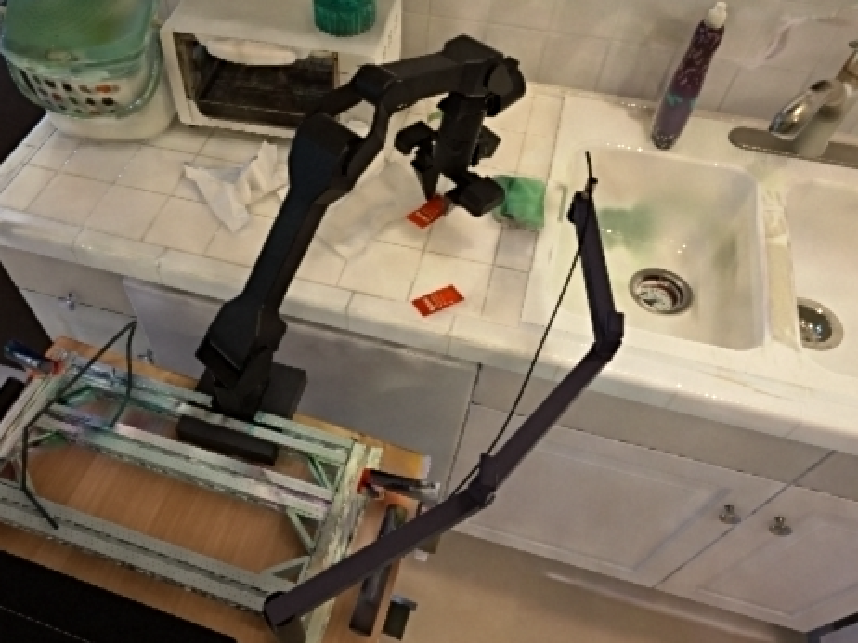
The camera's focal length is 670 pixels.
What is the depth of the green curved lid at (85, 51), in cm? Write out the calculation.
Actual size ~ 24.9 cm
Edges: (7, 62), (161, 42)
Size in pixels = sqrt((161 - 7)**2 + (62 - 42)**2) = 155 px
Depth = focal length * actual size / size in pixels = 670 * 24.9 / 155 = 107.6 cm
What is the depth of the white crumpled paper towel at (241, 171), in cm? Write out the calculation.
Actual size ~ 15.2 cm
Edges: (206, 199), (276, 145)
Size in pixels = sqrt((276 - 206)**2 + (199 - 145)**2) = 88 px
Depth = focal length * actual size / size in pixels = 670 * 15.2 / 88 = 115.7 cm
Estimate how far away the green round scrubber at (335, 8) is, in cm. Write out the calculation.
Actual size ~ 9.8 cm
Edges: (313, 8), (376, 8)
Size in pixels = 376 - 313 = 63 px
Depth = focal length * actual size / size in pixels = 670 * 9.8 / 63 = 104.2 cm
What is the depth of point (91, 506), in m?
0.883
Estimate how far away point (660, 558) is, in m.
1.385
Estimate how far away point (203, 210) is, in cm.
112.2
